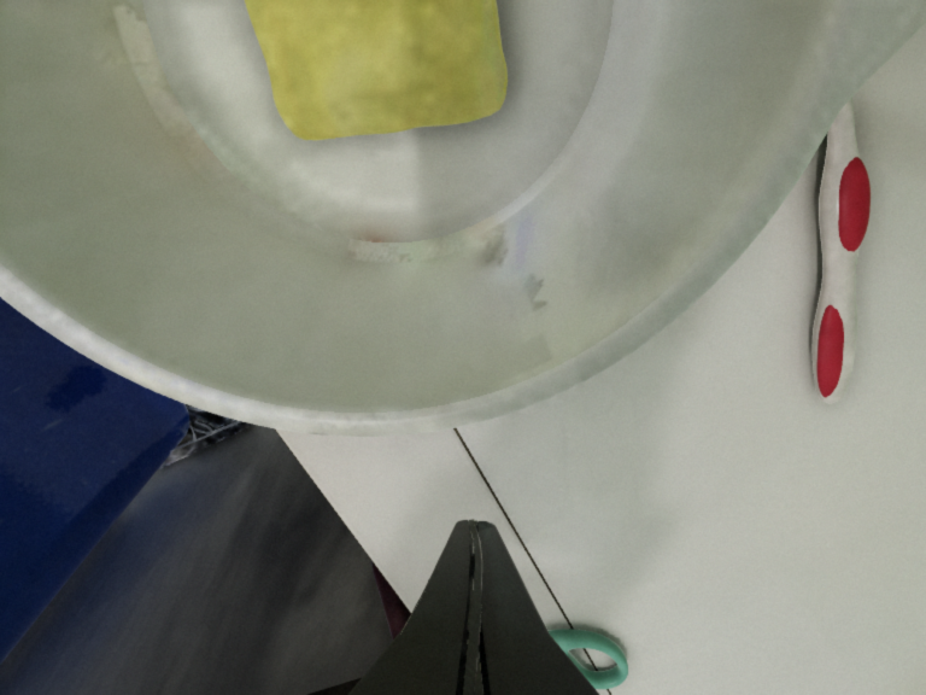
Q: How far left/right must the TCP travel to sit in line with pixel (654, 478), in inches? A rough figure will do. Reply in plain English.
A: 3 inches right to line up with pixel (654, 478).
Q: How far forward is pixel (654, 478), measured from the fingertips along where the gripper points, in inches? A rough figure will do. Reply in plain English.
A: Approx. 5 inches.
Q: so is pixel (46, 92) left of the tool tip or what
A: Yes.
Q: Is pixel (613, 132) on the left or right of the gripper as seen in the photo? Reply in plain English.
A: For pixel (613, 132), it's right.
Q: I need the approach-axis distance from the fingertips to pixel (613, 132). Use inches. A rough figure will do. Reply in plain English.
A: Around 4 inches forward.
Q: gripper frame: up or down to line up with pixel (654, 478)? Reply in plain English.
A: The gripper should go down.
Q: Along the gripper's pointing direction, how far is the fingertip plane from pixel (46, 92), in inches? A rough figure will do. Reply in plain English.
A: Still 3 inches.
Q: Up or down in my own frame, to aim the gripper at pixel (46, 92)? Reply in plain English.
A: Move up.
